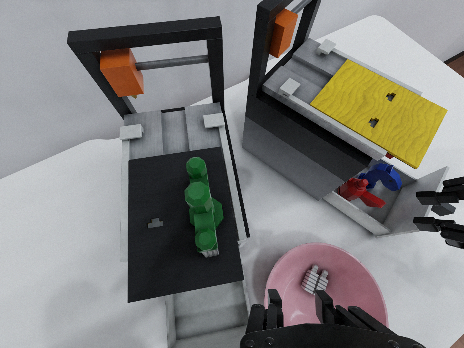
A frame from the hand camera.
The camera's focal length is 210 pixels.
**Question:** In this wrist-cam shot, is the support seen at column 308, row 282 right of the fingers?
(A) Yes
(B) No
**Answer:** (A) Yes

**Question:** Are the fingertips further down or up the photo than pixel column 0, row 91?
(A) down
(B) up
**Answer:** (A) down

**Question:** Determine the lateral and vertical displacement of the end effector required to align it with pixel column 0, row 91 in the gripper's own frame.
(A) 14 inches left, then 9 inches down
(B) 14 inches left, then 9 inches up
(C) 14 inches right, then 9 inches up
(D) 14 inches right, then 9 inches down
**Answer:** (B) 14 inches left, then 9 inches up

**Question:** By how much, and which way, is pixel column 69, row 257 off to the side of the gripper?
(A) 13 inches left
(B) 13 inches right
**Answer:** (A) 13 inches left

